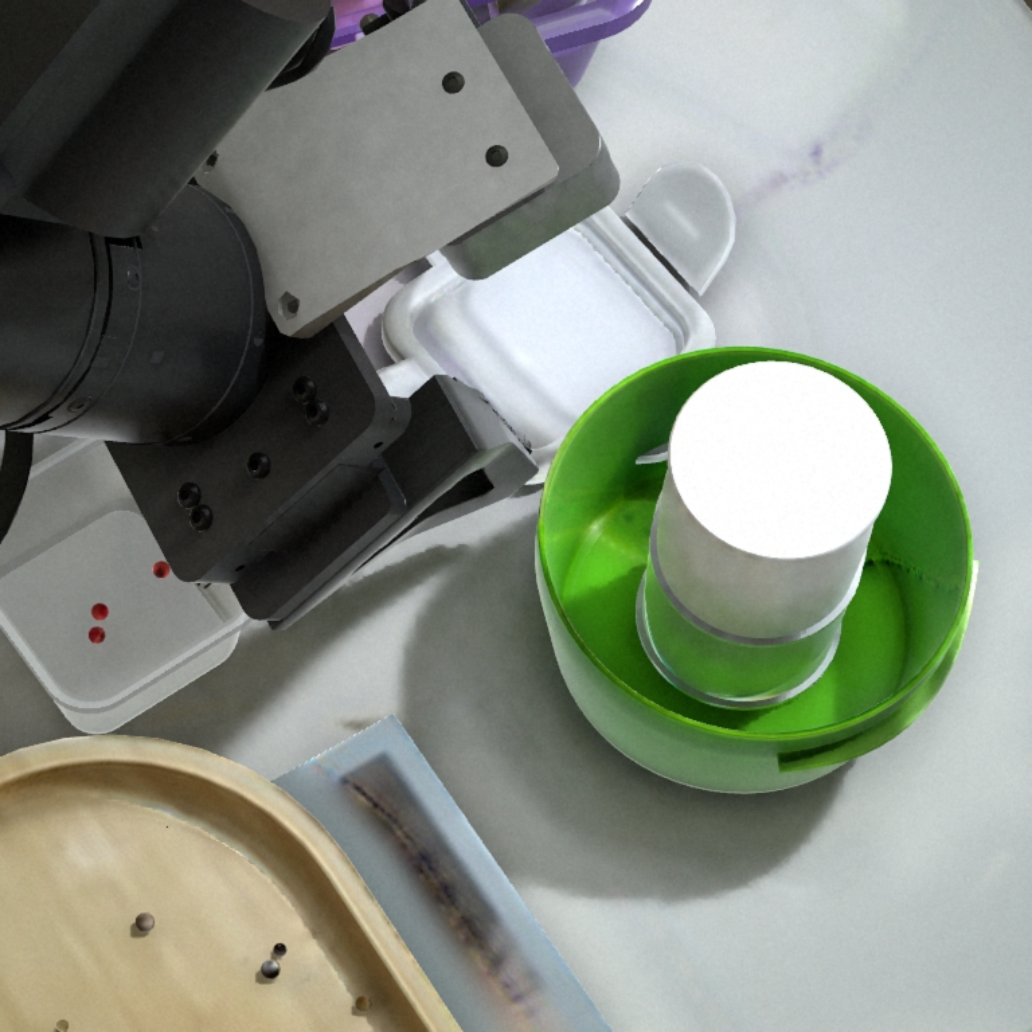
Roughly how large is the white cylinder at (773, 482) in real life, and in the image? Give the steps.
True size ≈ 6.6 cm
Edge pixels: (733, 644), (803, 365)
Size in the image = √((803 - 733)² + (644 - 365)²) = 288 px
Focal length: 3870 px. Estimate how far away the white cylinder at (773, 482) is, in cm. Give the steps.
Depth = focal length × true size / size in the image = 3870 × 6.6 / 288 = 88.7 cm
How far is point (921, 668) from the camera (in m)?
0.896
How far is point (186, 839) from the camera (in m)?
0.857
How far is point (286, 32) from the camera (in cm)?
72.9
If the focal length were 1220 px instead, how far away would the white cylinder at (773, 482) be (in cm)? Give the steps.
Depth = focal length × true size / size in the image = 1220 × 6.6 / 288 = 28.0 cm
